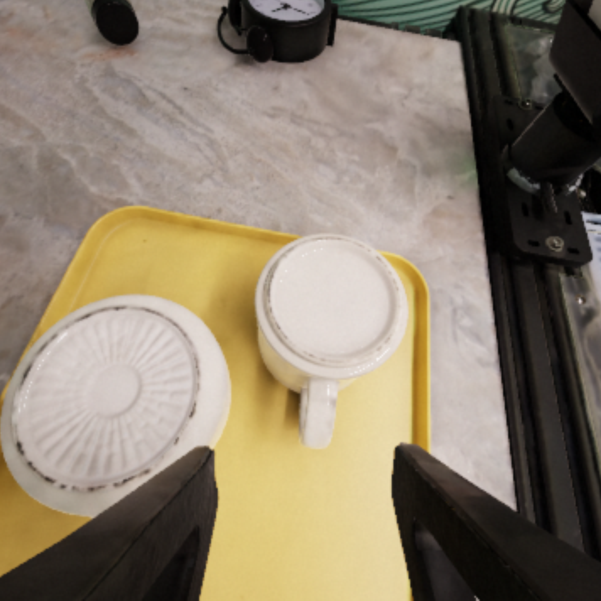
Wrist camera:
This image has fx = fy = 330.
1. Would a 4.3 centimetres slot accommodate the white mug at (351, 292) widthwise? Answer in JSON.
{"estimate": false}
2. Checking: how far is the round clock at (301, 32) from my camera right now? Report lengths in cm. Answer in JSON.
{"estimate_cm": 35.7}
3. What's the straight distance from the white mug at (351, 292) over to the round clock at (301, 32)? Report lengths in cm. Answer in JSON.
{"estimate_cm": 32.2}
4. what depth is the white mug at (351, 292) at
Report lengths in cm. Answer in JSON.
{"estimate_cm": 18.3}
